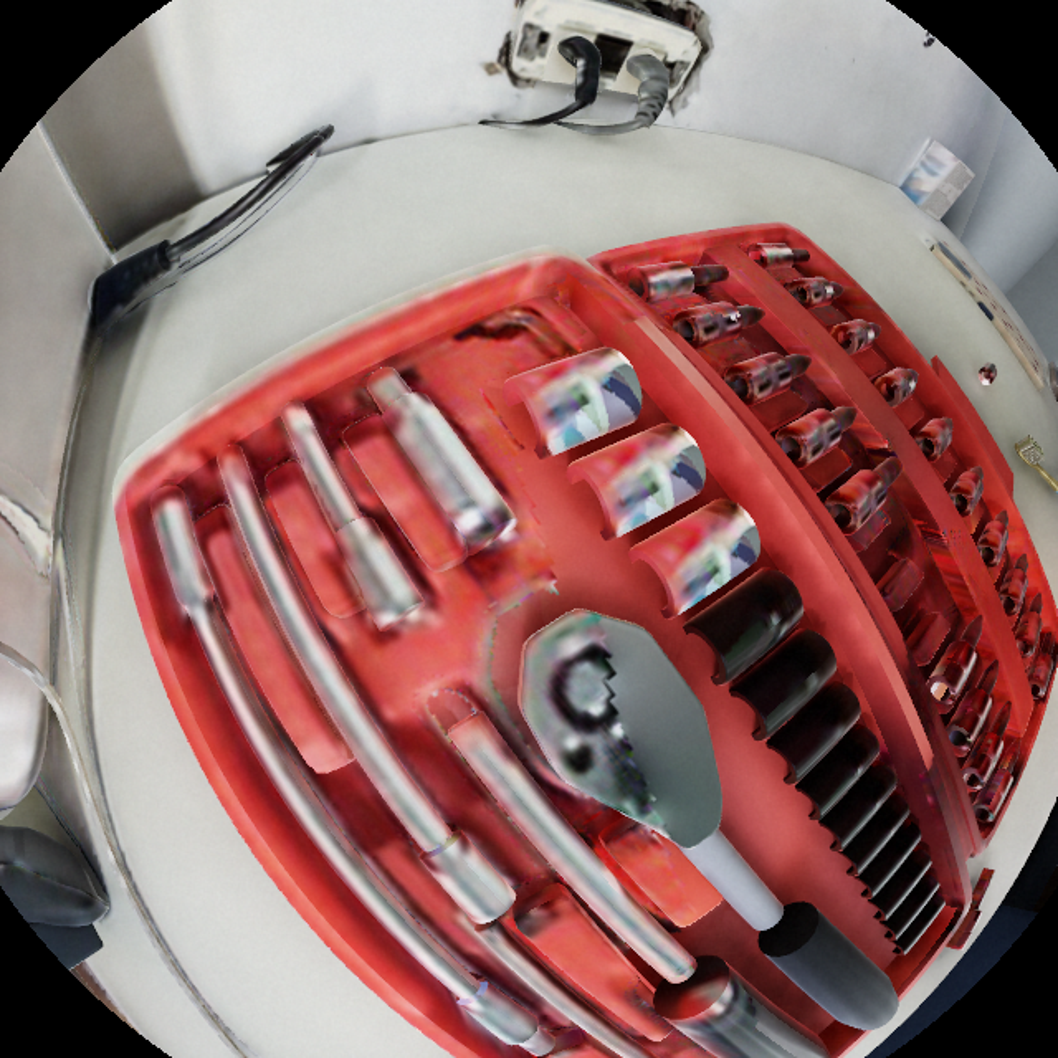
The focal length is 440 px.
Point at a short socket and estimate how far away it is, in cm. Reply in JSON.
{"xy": [690, 569], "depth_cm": 7.5}
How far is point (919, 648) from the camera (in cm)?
8.6
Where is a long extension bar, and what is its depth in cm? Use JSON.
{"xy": [212, 635], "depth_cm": 6.6}
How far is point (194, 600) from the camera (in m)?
0.067
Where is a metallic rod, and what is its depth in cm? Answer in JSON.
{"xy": [708, 981], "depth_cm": 4.6}
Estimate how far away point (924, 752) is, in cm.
6.4
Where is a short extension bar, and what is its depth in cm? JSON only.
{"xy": [390, 595], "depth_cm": 7.2}
